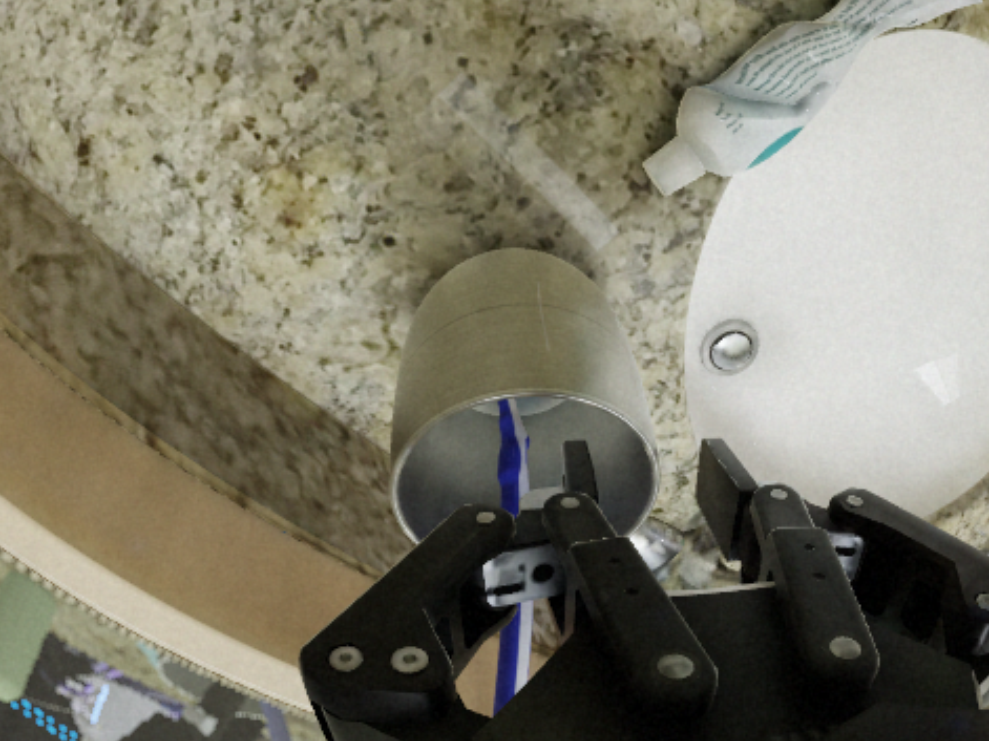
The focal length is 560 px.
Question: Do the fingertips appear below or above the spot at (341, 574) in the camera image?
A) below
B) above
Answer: B

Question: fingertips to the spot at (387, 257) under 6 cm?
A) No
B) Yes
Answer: A

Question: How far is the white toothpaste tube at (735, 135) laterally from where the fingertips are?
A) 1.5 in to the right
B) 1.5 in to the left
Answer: A

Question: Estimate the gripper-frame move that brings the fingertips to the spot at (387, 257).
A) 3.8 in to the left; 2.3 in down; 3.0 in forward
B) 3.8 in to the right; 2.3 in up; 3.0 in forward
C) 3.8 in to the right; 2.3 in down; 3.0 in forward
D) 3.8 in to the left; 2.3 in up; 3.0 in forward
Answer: D

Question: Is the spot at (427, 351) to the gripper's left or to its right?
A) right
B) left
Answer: B

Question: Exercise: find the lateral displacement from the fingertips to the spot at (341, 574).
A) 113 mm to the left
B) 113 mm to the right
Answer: A

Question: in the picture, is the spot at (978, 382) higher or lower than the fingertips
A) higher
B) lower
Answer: A

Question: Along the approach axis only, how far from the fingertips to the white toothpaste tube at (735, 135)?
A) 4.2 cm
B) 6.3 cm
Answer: A

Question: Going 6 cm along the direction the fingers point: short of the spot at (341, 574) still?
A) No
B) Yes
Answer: A

